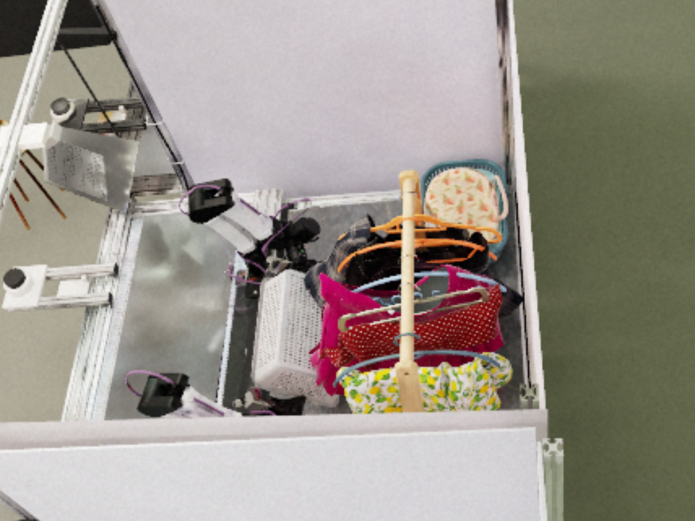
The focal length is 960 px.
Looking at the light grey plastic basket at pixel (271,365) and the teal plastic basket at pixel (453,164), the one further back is the teal plastic basket.
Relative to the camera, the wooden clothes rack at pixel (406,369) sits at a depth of 2.00 m.
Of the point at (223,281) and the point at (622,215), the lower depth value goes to the point at (223,281).
